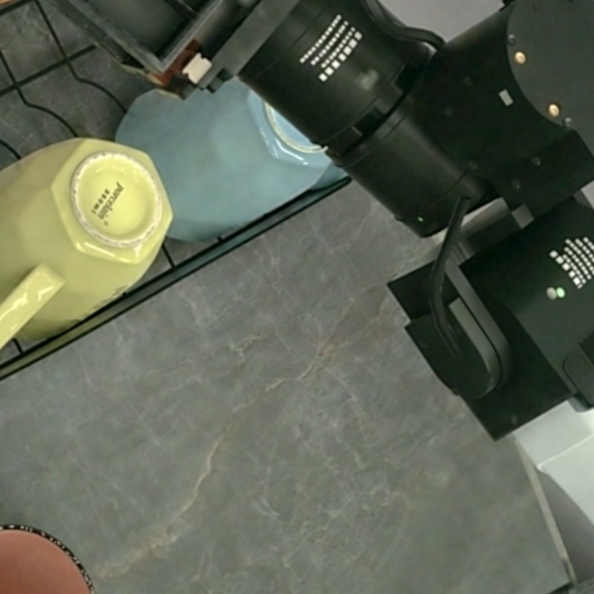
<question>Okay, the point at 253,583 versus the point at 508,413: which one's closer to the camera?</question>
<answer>point at 508,413</answer>
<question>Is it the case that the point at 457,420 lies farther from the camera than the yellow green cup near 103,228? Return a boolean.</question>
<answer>True</answer>
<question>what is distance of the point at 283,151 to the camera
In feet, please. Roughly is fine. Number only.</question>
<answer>4</answer>
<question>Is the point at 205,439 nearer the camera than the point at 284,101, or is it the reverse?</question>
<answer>point at 284,101</answer>
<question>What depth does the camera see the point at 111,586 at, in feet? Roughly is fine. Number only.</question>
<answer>5</answer>
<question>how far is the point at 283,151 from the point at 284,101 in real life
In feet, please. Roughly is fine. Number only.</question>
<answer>1</answer>
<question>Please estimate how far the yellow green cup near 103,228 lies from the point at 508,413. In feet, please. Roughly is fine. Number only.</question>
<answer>1</answer>
